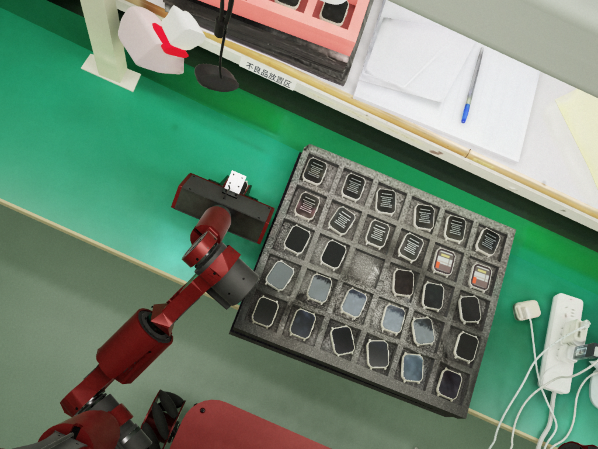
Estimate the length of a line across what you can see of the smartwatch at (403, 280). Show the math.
Physical size ≈ 4.8 cm
Opposite edges: (402, 296), (404, 270)
Apparent size = √((404 - 402)² + (296 - 270)²) = 26 px
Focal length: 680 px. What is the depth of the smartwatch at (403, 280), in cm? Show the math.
Depth = focal length · physical size / apparent size = 680 · 4.8 / 26 = 125.5 cm
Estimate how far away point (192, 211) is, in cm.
112.6
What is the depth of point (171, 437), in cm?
175.5
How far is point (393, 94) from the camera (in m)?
1.117
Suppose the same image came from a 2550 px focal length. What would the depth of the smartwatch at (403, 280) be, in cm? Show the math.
Depth = focal length · physical size / apparent size = 2550 · 4.8 / 26 = 470.8 cm
